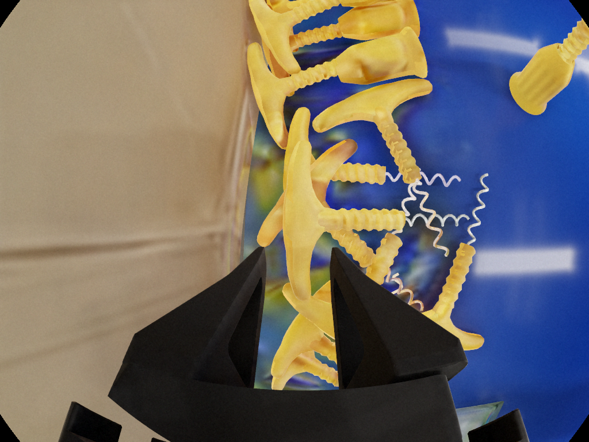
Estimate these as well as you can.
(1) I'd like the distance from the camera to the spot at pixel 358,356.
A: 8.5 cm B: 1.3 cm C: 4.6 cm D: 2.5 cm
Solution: A
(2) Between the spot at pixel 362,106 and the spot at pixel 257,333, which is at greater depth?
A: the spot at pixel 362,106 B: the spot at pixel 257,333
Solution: A
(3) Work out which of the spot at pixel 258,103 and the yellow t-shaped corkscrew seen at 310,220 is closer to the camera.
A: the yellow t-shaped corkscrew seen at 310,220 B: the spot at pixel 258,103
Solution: A
